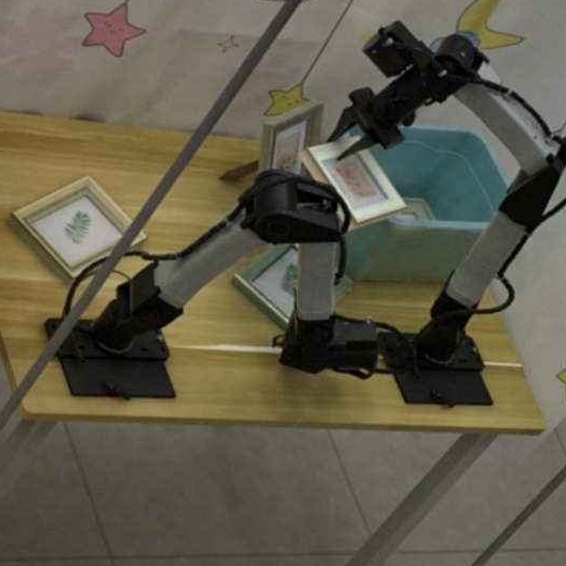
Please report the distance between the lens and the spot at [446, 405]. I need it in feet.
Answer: It's 14.0 ft away.
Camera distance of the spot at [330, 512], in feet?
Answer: 16.7 ft.
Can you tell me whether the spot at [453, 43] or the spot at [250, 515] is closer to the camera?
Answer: The spot at [453, 43] is in front.
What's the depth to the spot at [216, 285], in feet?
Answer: The spot at [216, 285] sits about 13.7 ft away.
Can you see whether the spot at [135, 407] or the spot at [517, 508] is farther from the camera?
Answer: The more distant is the spot at [517, 508].
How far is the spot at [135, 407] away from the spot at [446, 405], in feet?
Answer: Roughly 2.0 ft.
